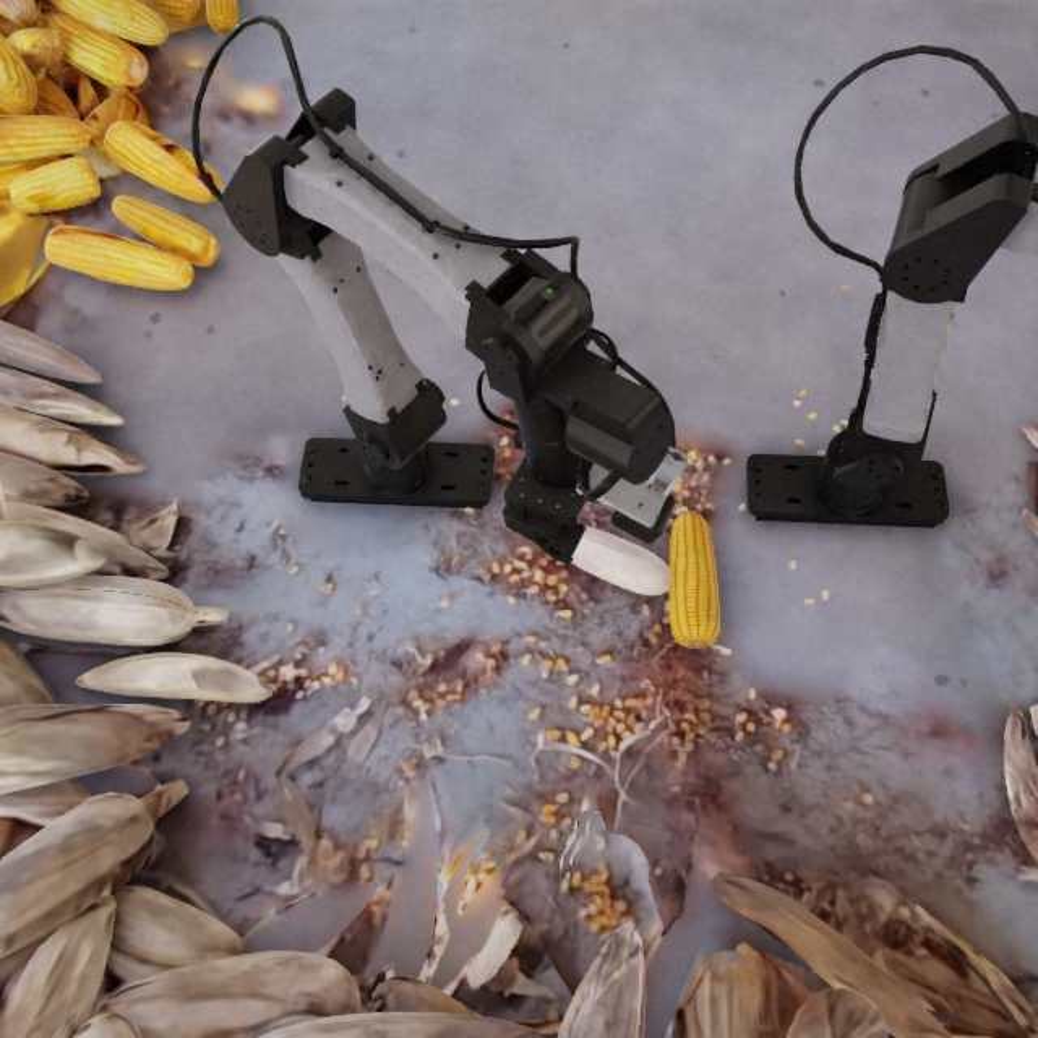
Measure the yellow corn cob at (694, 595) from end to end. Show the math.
Physical span ≈ 14.0 cm
Edges: (694, 512), (694, 648)
Span in the image = 648 − 512 = 136 px
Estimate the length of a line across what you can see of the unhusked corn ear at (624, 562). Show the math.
Physical span ≈ 4.5 cm
Edges: (615, 585), (633, 543)
Span in the image = √((633 − 615)² + (585 − 543)²) = 46 px
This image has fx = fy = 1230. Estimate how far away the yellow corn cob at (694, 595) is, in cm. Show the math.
Distance = focal length × physical span ÷ span in the image = 1230 × 14.0 ÷ 136 = 126.6 cm
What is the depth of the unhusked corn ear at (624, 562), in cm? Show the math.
Distance = focal length × physical span ÷ span in the image = 1230 × 4.5 ÷ 46 = 120.3 cm
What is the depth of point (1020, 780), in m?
1.098
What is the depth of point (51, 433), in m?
1.278
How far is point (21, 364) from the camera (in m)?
1.344
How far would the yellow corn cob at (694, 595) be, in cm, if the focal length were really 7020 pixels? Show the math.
Distance = focal length × physical span ÷ span in the image = 7020 × 14.0 ÷ 136 = 722.6 cm
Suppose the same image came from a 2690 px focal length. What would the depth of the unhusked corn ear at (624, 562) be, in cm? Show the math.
Distance = focal length × physical span ÷ span in the image = 2690 × 4.5 ÷ 46 = 263.2 cm
